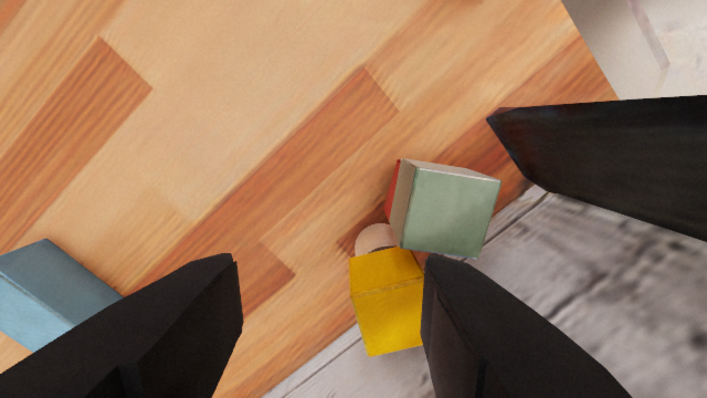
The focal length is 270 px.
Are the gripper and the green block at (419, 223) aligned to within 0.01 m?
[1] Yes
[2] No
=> [2] No
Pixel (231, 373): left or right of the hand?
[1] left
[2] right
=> [1] left
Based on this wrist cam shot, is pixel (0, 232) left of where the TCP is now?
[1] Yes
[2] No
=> [1] Yes
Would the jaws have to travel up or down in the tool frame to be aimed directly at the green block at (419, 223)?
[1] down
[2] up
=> [2] up
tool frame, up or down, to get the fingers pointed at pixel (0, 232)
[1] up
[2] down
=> [2] down
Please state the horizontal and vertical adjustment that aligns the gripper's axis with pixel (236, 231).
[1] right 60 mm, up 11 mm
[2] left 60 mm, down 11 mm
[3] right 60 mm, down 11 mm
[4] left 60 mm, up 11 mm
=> [2] left 60 mm, down 11 mm
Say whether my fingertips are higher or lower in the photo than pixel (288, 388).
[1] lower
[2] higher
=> [2] higher
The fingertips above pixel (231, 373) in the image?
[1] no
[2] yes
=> [2] yes
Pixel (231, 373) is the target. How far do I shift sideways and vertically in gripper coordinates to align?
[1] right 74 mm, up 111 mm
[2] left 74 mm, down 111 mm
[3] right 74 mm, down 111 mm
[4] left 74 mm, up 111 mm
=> [2] left 74 mm, down 111 mm
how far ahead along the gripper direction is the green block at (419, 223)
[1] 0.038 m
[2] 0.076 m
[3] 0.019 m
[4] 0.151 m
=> [3] 0.019 m
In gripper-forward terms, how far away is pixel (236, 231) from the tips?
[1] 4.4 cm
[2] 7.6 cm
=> [2] 7.6 cm
